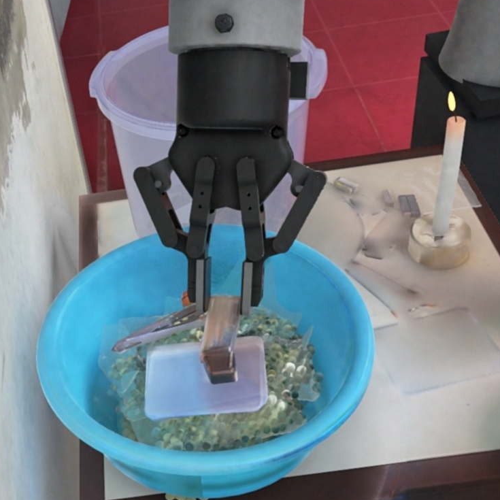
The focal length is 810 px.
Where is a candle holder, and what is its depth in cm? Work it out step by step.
Pixel: (434, 245)
Edge pixels: (434, 267), (463, 118)
Span in the image = √((463 − 434)² + (267 − 118)²) = 152 px
True span ≈ 14.1 cm
Depth = focal length × true span / span in the image = 810 × 14.1 / 152 = 75.1 cm
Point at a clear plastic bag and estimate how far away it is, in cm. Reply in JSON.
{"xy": [122, 367], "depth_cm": 62.9}
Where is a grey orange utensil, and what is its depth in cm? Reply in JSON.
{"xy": [122, 345], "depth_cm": 64.1}
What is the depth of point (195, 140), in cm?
54.1
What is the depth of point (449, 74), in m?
0.958
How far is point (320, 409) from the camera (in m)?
0.635
